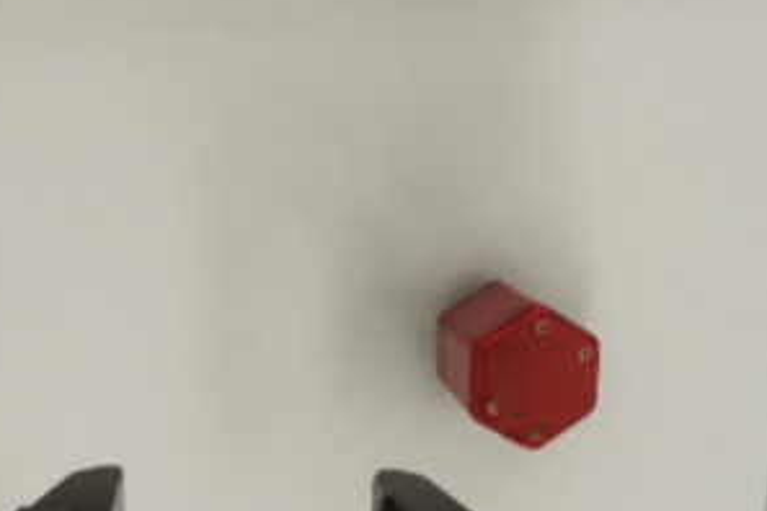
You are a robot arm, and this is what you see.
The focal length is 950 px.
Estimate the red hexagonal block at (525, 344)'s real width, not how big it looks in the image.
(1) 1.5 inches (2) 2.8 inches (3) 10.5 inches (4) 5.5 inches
(1)
